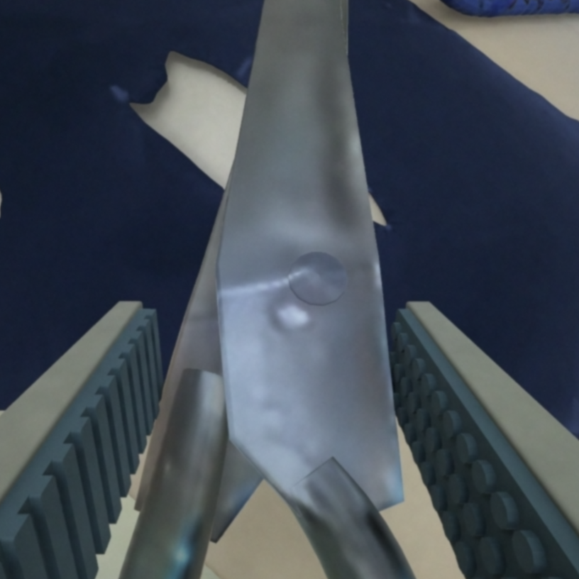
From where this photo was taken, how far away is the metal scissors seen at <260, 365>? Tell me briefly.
Roughly 3.0 inches.
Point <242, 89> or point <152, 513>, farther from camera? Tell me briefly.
point <242, 89>
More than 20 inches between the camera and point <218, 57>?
No.
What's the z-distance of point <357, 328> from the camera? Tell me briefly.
3.1 inches.
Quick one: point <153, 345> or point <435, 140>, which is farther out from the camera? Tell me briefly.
My answer is point <435, 140>.
